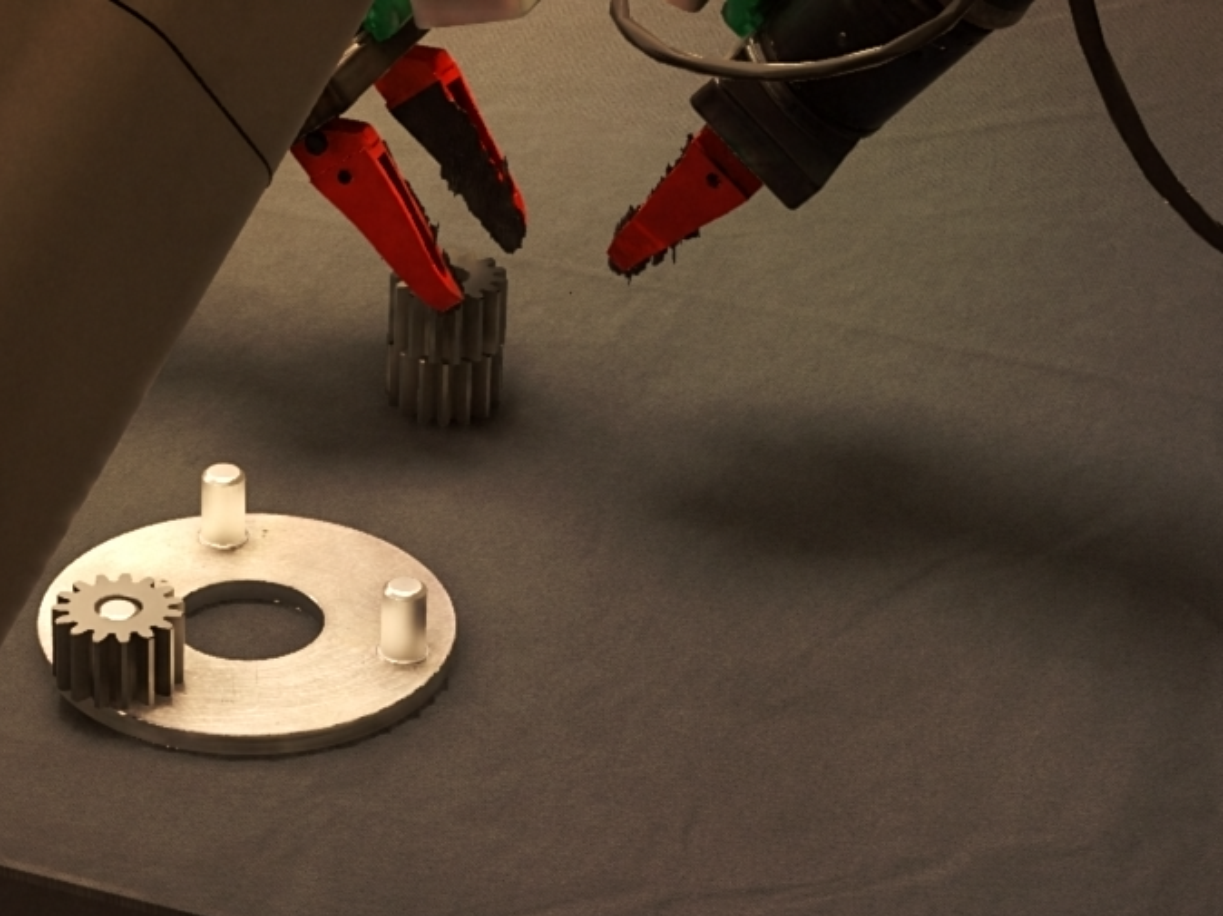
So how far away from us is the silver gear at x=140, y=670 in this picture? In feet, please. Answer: 4.3
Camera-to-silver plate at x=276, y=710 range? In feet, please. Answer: 4.3
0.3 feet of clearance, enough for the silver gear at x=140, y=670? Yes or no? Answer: yes
